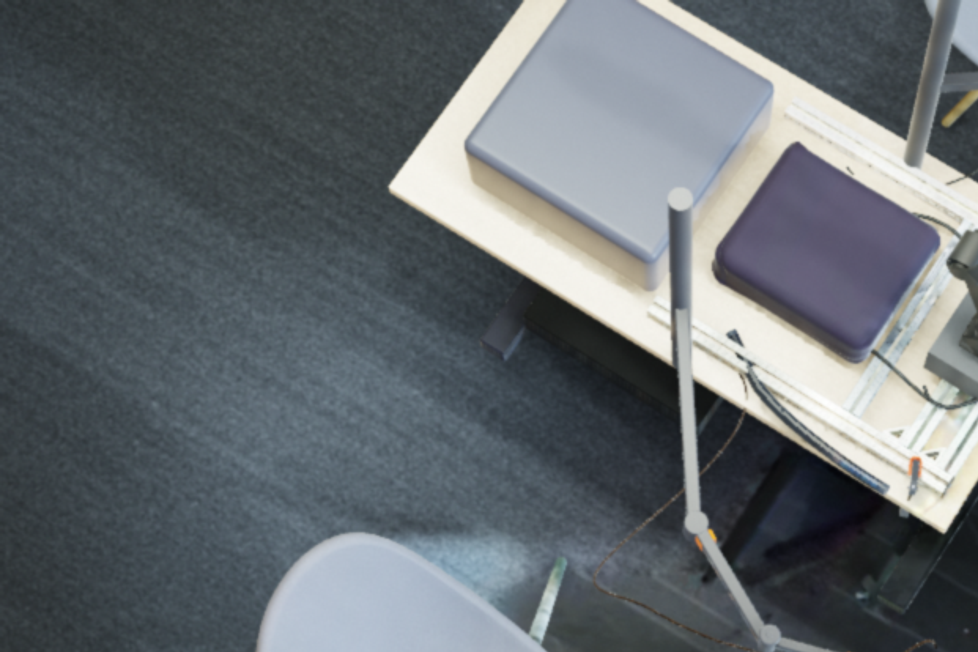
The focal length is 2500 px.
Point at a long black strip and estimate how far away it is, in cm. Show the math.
Position in the image: (832, 454)
Edges: (744, 371), (878, 492)
Size in pixels = √((878 - 744)² + (492 - 371)²) = 181 px
Actual size ≈ 32.8 cm
Distance = focal length · actual size / size in pixels = 2500 · 32.8 / 181 = 453.0 cm
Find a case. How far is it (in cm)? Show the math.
Position in the image: (596, 82)
Edges: (553, 234), (683, 28)
Size in pixels = √((683 - 553)² + (234 - 28)²) = 244 px
Actual size ≈ 44.6 cm
Distance = focal length · actual size / size in pixels = 2500 · 44.6 / 244 = 457.0 cm
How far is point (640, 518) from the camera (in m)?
5.465
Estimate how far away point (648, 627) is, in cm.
539.5
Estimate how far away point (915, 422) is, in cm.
452.7
